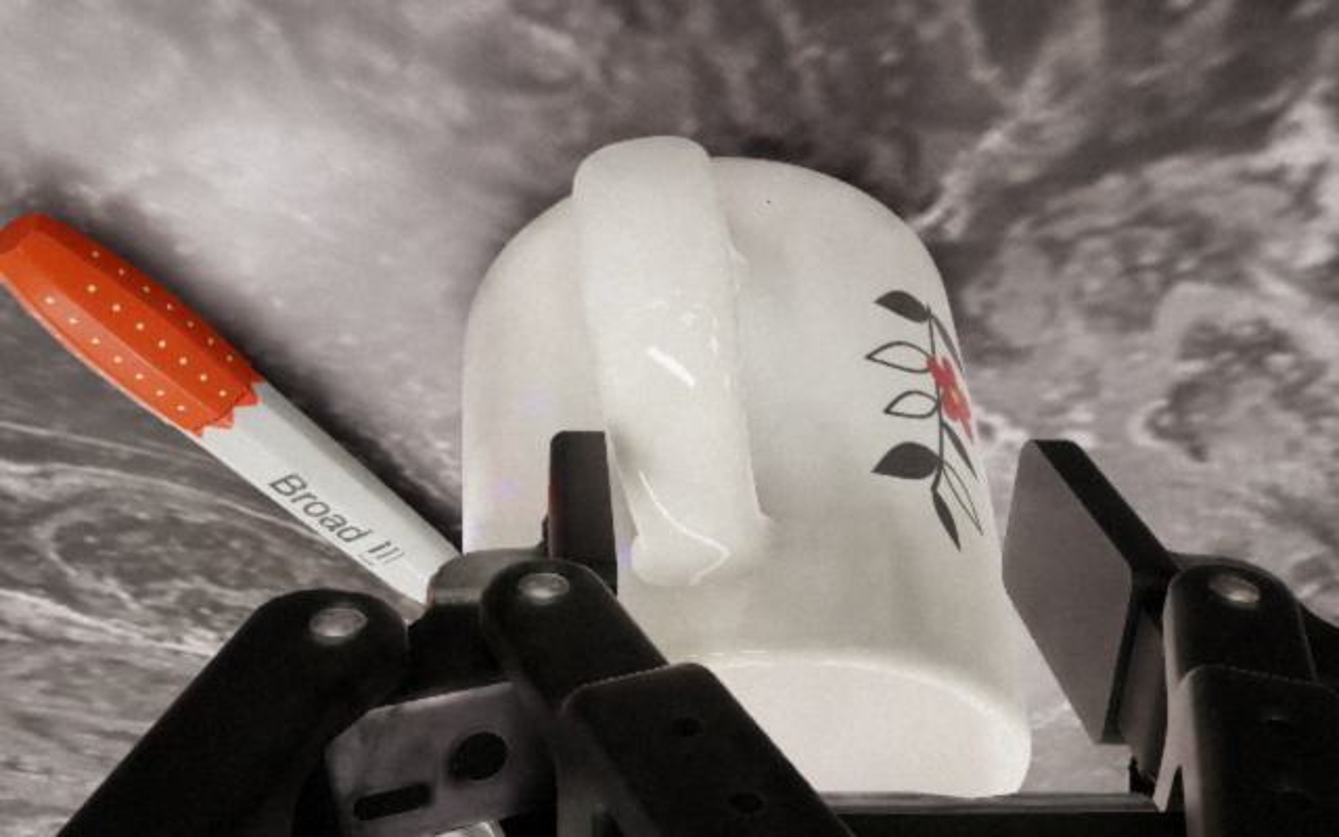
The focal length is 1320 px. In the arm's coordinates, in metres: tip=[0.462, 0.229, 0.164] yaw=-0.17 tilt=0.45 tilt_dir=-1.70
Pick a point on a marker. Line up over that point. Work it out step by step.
Marker: pixel (268, 453)
Going straight down, the gripper lands at: (743, 86)
Offset right in the picture ≈ -0.093 m
Offset up in the picture ≈ -0.082 m
Picture right, in the arm's axes = (cos(yaw), sin(yaw)) = (cos(-0.17), sin(-0.17)) = (0.986, -0.169)
Picture up, in the arm's axes = (-sin(yaw), cos(yaw)) = (0.169, 0.986)
Move = offset right * picture right + offset up * picture up = -0.093 * (0.986, -0.169) + (-0.082) * (0.169, 0.986) = (-0.106, -0.065) m
Target = tip + move = (0.462, 0.229) + (-0.106, -0.065) = (0.356, 0.164) m
Distance to move = sqrt((-0.106)^2 + (-0.065)^2) = 0.124 m
Already lined up (within 0.02 m)? 0.124 >= 0.02, so no
